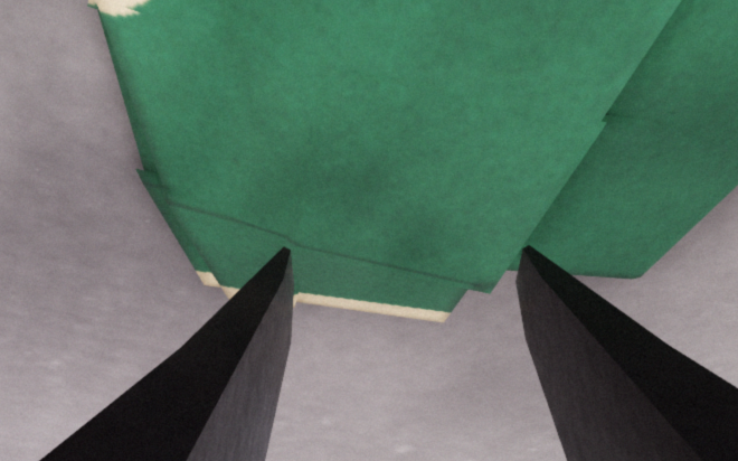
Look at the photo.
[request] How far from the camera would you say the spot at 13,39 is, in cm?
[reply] Looks like 17.7 cm.
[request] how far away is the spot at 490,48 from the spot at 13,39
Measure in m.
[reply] Looks like 0.147 m.
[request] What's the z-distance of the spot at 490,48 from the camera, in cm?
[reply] Around 14.7 cm.
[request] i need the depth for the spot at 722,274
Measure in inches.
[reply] Approximately 11.2 in.
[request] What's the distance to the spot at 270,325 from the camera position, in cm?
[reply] Around 10.1 cm.
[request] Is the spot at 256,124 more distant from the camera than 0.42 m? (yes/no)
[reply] No
